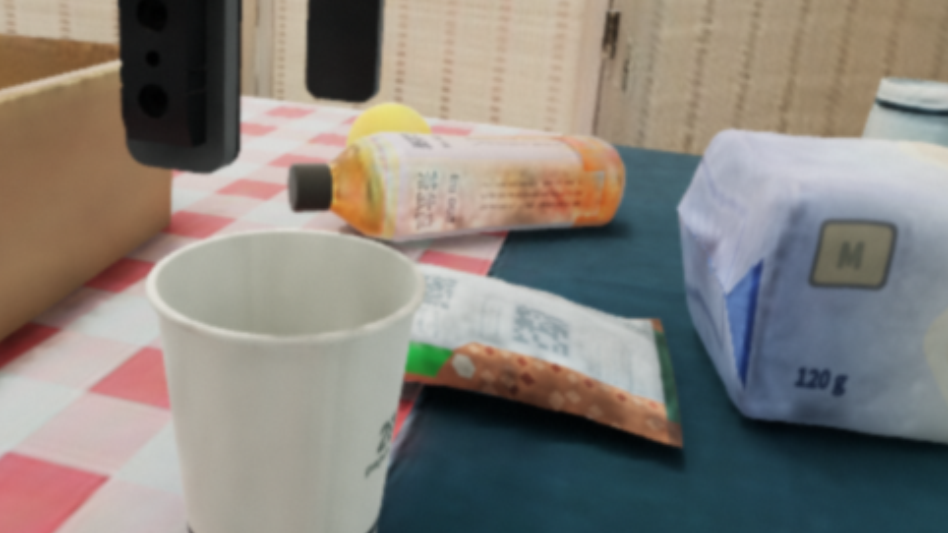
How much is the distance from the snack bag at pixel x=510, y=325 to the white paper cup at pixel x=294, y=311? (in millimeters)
approximately 103mm

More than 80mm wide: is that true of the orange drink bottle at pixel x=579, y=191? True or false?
false

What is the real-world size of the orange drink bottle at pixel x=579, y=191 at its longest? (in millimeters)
approximately 187mm

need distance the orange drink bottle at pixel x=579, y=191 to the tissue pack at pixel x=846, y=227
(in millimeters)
approximately 229mm

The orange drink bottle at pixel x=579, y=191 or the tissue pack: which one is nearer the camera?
the tissue pack

